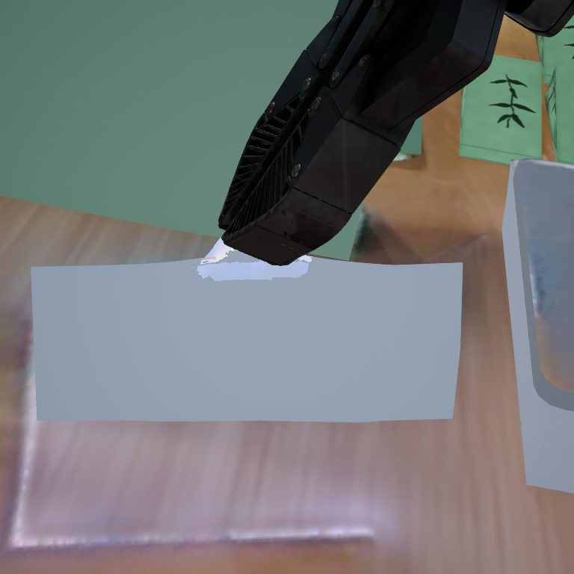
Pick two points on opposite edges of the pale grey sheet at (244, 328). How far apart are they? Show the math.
Actual span ≈ 16.8 cm
Edges: (32, 328), (461, 330)
Span in pixels = √((461 - 32)² + (330 - 328)²) = 429 px
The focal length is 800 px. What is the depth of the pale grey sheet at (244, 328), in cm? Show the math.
Distance from the camera = focal length · actual span / span in pixels = 800 · 16.8 / 429 = 31.3 cm
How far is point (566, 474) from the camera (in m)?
0.32
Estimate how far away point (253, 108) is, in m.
0.40
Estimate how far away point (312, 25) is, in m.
0.37
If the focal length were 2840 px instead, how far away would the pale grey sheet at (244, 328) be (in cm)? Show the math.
Distance from the camera = focal length · actual span / span in pixels = 2840 · 16.8 / 429 = 111.2 cm
